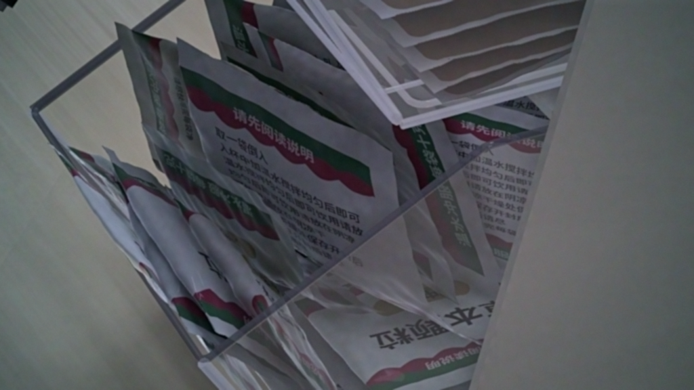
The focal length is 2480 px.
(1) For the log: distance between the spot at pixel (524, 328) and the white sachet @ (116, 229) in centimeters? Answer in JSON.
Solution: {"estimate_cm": 10.9}
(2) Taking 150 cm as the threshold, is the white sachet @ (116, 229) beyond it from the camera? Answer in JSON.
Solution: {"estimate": false}
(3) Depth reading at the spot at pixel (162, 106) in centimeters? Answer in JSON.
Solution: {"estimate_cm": 69.5}
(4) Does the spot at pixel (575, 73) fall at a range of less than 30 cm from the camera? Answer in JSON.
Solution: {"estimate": false}
